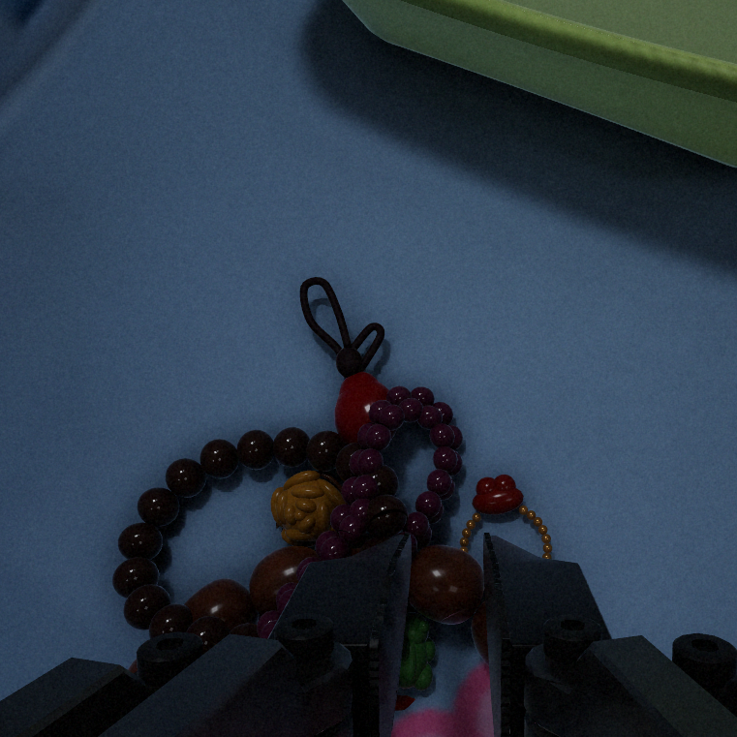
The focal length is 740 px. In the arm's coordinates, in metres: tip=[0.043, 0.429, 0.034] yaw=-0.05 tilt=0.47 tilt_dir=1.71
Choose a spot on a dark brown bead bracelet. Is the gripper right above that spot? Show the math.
Dark brown bead bracelet: at (187, 477)
Spot straight below the gripper: (456, 557)
Error right in the picture ≈ -0.068 m
Error up in the picture ≈ 0.021 m
Picture right, in the arm's axes = (cos(yaw), sin(yaw)) = (cos(-0.05), sin(-0.05)) = (0.999, -0.050)
Picture up, in the arm's axes = (-sin(yaw), cos(yaw)) = (0.050, 0.999)
Move = error right * picture right + error up * picture up = -0.068 * (0.999, -0.050) + 0.021 * (0.050, 0.999) = (-0.067, 0.024) m
New position = tip + move = (0.043, 0.429) + (-0.067, 0.024) = (-0.024, 0.453) m
Distance to move = sqrt((-0.067)^2 + 0.024^2) = 0.071 m
Lined up (within 0.02 m)? 0.071 >= 0.02, so no
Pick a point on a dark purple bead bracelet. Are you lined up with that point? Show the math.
Dark purple bead bracelet: at (395, 412)
Spot straight below the gripper: (456, 557)
Error right in the picture ≈ -0.015 m
Error up in the picture ≈ 0.034 m
Picture right, in the arm's axes = (cos(yaw), sin(yaw)) = (cos(-0.05), sin(-0.05)) = (0.999, -0.050)
Picture up, in the arm's axes = (-sin(yaw), cos(yaw)) = (0.050, 0.999)
Move = error right * picture right + error up * picture up = -0.015 * (0.999, -0.050) + 0.034 * (0.050, 0.999) = (-0.013, 0.035) m
New position = tip + move = (0.043, 0.429) + (-0.013, 0.035) = (0.030, 0.464) m
Distance to move = sqrt((-0.013)^2 + 0.035^2) = 0.037 m
Lined up (within 0.02 m)? 0.037 >= 0.02, so no
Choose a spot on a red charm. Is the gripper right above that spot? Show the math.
Red charm: at (368, 388)
Spot straight below the gripper: (456, 557)
Error right in the picture ≈ -0.023 m
Error up in the picture ≈ 0.042 m
Picture right, in the arm's axes = (cos(yaw), sin(yaw)) = (cos(-0.05), sin(-0.05)) = (0.999, -0.050)
Picture up, in the arm's axes = (-sin(yaw), cos(yaw)) = (0.050, 0.999)
Move = error right * picture right + error up * picture up = -0.023 * (0.999, -0.050) + 0.042 * (0.050, 0.999) = (-0.021, 0.043) m
New position = tip + move = (0.043, 0.429) + (-0.021, 0.043) = (0.022, 0.472) m
Distance to move = sqrt((-0.021)^2 + 0.043^2) = 0.048 m
Lined up (within 0.02 m)? 0.048 >= 0.02, so no
